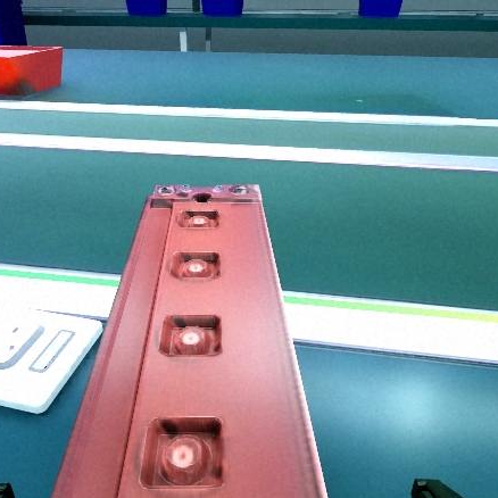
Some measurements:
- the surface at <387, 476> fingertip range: 9.3 cm
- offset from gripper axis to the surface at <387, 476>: right: 6.1 cm and down: 5.4 cm
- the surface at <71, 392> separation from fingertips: 11.7 cm
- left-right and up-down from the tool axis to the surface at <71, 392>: left: 6.4 cm and down: 4.9 cm
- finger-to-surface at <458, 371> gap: 15.4 cm
